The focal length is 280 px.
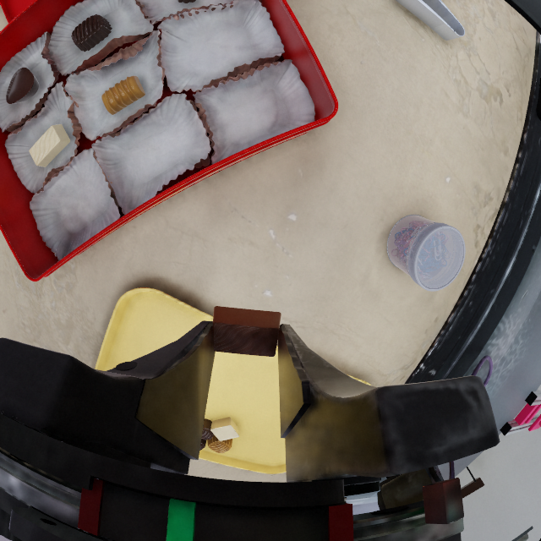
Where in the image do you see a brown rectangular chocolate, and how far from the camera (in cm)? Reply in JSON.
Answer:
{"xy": [262, 338], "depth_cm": 13.6}

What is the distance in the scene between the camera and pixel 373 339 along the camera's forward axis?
11.35 inches

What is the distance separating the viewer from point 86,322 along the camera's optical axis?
0.793 ft

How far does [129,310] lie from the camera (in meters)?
0.24

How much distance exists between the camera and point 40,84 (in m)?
0.15

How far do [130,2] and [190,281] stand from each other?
10.20 inches

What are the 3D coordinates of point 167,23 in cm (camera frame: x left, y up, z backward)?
(7.8, 18.8, -14.4)

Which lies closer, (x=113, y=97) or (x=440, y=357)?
(x=113, y=97)

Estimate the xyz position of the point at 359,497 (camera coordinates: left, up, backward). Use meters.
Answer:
(-0.201, -0.511, -0.465)

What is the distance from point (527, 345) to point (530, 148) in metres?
0.35

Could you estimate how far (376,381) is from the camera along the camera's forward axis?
0.32 metres

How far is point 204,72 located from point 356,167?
147mm

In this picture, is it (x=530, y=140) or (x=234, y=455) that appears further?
(x=234, y=455)

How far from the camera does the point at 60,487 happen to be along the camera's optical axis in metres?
0.02

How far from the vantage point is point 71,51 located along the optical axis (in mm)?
144

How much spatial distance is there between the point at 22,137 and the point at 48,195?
0.216 feet

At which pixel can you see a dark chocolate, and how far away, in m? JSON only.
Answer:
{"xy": [29, 85], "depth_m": 0.137}

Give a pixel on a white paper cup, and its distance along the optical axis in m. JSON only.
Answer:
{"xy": [217, 44], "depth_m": 0.167}

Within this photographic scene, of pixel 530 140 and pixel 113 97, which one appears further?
pixel 530 140

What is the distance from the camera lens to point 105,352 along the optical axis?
0.24 meters
